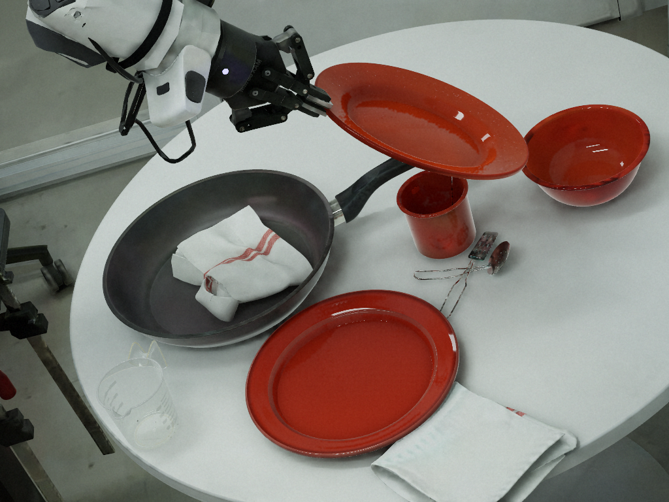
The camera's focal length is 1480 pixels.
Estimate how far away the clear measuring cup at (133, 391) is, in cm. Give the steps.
Real span ~ 10.9 cm
Opposite edges: (126, 359), (148, 449)
Apparent span = sqrt((148 - 126)**2 + (449 - 359)**2) = 93 px
Distance from the camera = focal length * real span / apparent span = 1480 * 10.9 / 93 = 173.5 cm
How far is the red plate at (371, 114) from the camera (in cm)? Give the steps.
Real span ~ 25.8 cm
Opposite edges: (314, 81), (527, 161)
Apparent span = sqrt((527 - 314)**2 + (161 - 81)**2) = 228 px
Distance from the camera = focal length * real span / apparent span = 1480 * 25.8 / 228 = 167.5 cm
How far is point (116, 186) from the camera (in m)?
3.461
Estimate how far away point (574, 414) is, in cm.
163.0
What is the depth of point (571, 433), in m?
1.602
